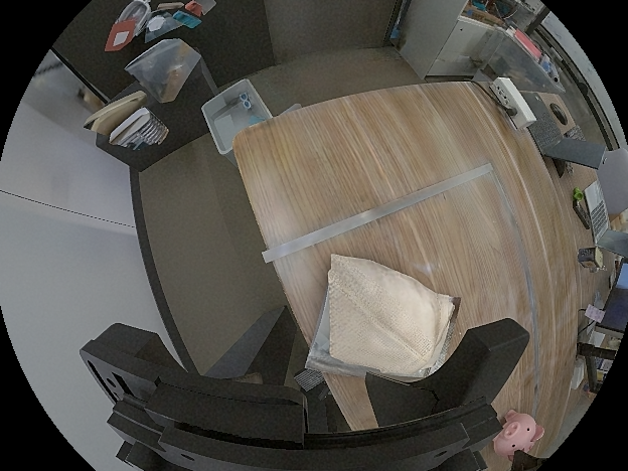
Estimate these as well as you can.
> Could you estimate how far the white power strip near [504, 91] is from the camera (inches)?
12.9 inches.
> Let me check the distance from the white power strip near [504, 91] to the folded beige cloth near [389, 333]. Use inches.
24.6 inches.
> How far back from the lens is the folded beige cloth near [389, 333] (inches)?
10.1 inches.
